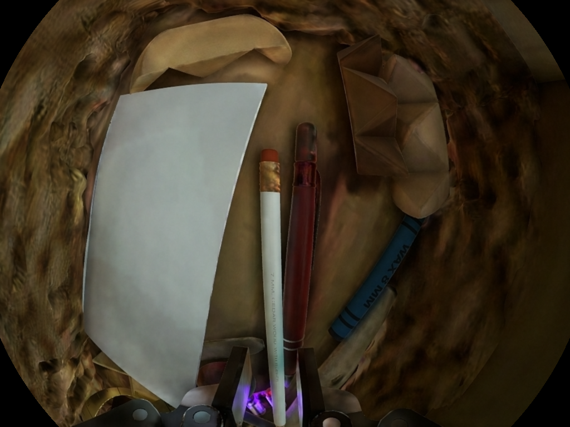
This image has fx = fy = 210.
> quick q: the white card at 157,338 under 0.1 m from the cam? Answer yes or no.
Yes.
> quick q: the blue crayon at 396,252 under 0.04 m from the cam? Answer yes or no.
No.
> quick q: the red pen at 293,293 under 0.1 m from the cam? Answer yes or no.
Yes.
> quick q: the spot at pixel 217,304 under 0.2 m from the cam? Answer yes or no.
Yes.
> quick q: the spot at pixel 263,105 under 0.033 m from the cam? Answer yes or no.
No.
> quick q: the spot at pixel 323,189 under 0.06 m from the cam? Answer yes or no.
No.
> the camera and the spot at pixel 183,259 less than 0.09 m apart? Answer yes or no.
Yes.
